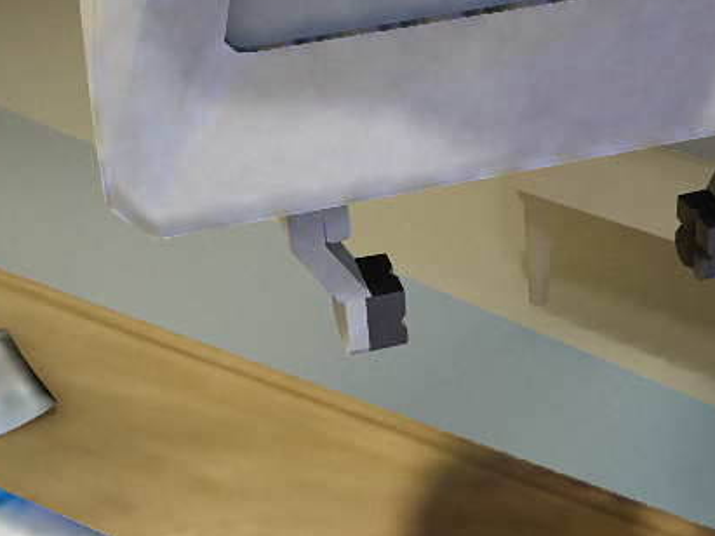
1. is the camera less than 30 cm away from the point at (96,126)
Yes.
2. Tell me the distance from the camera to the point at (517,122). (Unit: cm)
26.7
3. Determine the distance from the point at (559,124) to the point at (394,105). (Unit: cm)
3.7
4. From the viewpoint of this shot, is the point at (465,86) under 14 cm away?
No.
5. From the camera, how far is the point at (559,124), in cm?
26.9
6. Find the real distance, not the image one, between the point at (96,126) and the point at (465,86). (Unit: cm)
7.5
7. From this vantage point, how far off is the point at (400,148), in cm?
26.3
